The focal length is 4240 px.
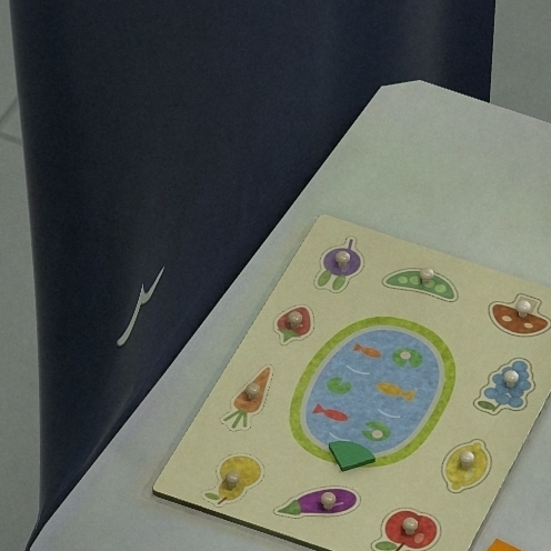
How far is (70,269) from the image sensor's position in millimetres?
2861

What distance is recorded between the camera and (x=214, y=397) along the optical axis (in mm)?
3064

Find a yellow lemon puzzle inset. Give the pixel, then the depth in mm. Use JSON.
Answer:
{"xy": [472, 469], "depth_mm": 3017}

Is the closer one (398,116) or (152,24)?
(152,24)

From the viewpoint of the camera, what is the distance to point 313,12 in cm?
317.9

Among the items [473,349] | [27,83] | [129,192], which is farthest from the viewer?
[473,349]

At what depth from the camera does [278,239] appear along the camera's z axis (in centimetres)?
318.5

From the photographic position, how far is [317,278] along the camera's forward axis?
123.95 inches

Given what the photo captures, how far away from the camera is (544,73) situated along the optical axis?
14.429 feet

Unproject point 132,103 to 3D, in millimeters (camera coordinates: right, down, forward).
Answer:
(-97, -116, 2873)

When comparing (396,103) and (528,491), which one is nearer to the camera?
(528,491)

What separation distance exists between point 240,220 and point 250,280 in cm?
5.4

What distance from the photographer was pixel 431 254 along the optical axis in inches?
124.66

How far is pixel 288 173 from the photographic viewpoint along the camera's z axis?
3.249 meters

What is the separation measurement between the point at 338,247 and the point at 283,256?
4.1cm

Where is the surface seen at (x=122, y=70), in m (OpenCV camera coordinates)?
(-0.102, -0.137, 2.837)

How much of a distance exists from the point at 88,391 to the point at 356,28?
0.461 metres

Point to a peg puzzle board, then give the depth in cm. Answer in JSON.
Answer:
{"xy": [426, 362], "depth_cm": 308.9}

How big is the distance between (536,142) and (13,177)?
1.126 m
